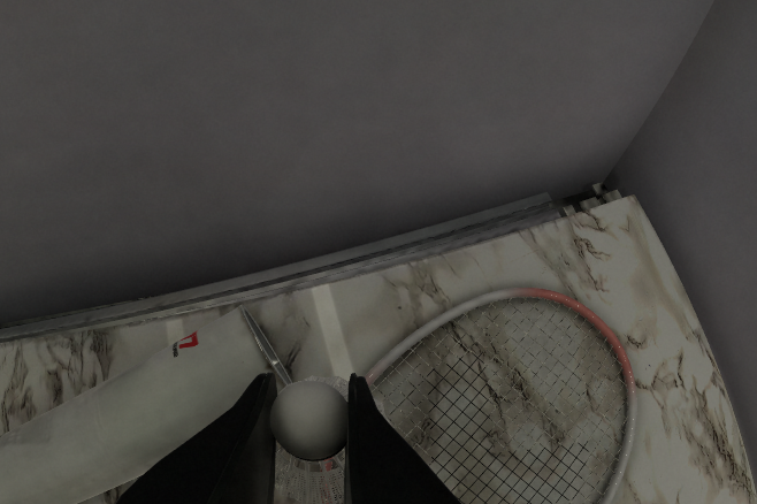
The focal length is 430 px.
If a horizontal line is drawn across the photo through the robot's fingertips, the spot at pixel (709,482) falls below it.
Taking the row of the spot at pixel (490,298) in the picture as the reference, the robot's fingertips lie below it.
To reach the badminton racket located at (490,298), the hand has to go right.
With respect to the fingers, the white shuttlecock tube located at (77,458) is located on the left.
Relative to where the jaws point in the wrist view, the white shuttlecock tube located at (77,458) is 77 mm down.
